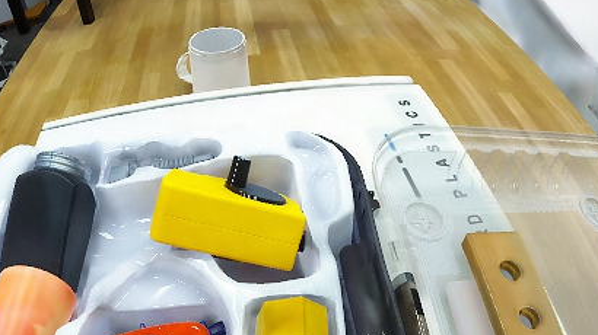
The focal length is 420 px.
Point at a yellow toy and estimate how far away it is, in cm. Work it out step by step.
Pixel: (190, 210)
Opposite edges: (159, 189), (304, 226)
Size in pixels = √((304 - 159)² + (226 - 189)²) = 150 px
Actual size ≈ 6.2 cm
Depth = focal length · actual size / size in pixels = 420 · 6.2 / 150 = 17.4 cm
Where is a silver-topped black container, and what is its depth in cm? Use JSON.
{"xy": [47, 232], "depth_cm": 17.5}
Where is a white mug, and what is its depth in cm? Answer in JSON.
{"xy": [222, 48], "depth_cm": 48.3}
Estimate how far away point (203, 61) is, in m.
0.432
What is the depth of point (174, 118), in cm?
30.7
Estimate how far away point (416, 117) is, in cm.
30.7
